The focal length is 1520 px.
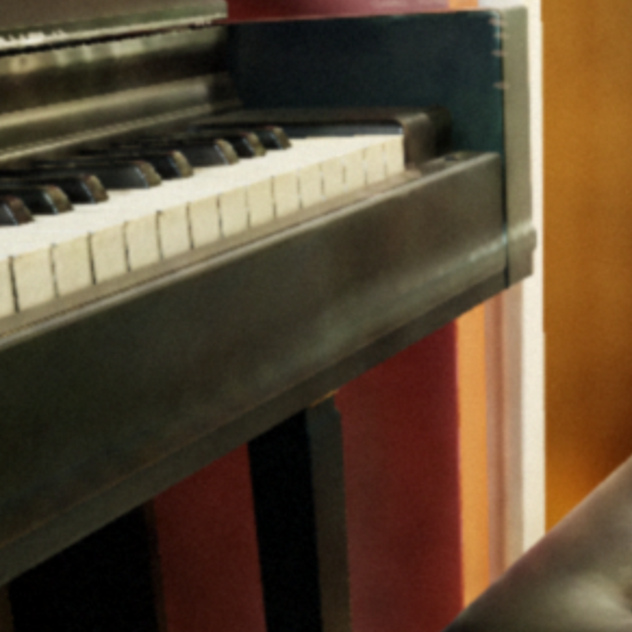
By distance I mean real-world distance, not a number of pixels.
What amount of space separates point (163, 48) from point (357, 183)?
0.562 ft

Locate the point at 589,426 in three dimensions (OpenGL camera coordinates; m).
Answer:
(0.328, -0.134, -1.843)

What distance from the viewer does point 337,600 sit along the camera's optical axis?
40.46 inches

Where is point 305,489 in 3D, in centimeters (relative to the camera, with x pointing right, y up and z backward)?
(-0.7, -11.3, -98.7)

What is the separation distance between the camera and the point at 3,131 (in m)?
0.759

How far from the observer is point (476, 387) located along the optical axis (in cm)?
119.2

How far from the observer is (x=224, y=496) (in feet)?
4.232

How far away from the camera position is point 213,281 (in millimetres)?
614

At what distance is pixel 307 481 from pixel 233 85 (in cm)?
25.6

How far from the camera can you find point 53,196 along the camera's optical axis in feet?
2.127

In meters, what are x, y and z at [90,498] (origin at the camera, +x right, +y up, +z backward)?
(-0.082, -0.066, -0.546)

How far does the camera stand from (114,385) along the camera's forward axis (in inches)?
21.91

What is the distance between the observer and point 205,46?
3.027 feet

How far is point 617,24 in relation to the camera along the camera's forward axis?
1719mm
